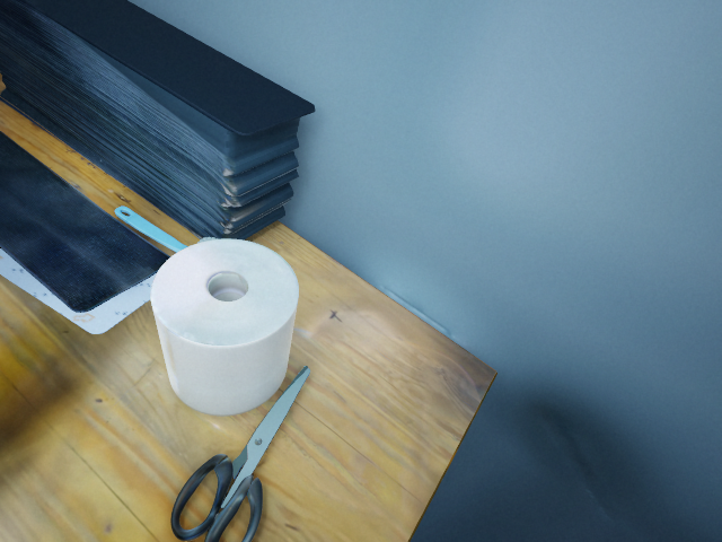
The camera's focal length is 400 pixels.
Q1. Tell me the distance from the camera to the light blue brush at column 156, row 236. (in centimetres)
A1. 44.1 cm

Q2. How far is the white roll at column 201, row 328 from me, looking through this camera? (in centimetres)
A2. 26.5 cm

Q3. What's nearer the camera in this picture, the white printed sheet at column 24, row 279 or the scissors at column 246, row 486?
A3. the scissors

Q4. Could you estimate how far the black material strip at column 95, row 265 is from the camera? (in centimetres)
A4. 40.2 cm

Q5. Which is nearest the camera out of the surface at column 295, row 391 and the surface at column 245, row 484?
A5. the surface at column 245, row 484

Q6. Which is closest to the camera between the surface at column 112, row 125 and the surface at column 96, row 299?
A6. the surface at column 96, row 299

Q7. Please give distance of the white printed sheet at column 24, row 279 from the scissors at column 246, row 486. (in centimetres)
A7. 28.9 cm

